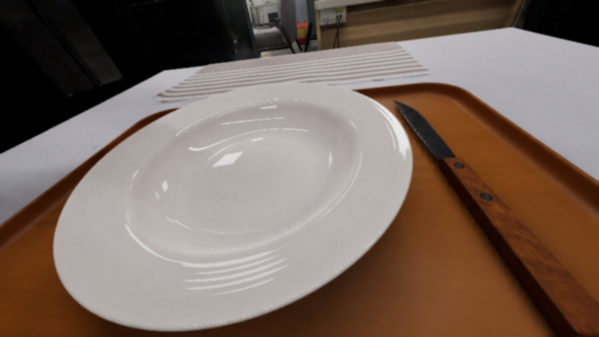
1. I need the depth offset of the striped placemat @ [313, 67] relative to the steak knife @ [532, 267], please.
305 millimeters.
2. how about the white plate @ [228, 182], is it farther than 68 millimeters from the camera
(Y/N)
Y.
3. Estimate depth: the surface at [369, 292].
95 millimeters.
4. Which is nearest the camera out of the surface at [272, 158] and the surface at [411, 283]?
The surface at [411, 283].
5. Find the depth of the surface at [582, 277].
89 millimeters.
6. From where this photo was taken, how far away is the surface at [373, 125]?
140 millimeters.
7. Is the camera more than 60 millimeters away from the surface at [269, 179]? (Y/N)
Y.
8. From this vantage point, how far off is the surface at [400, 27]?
1380 millimeters.
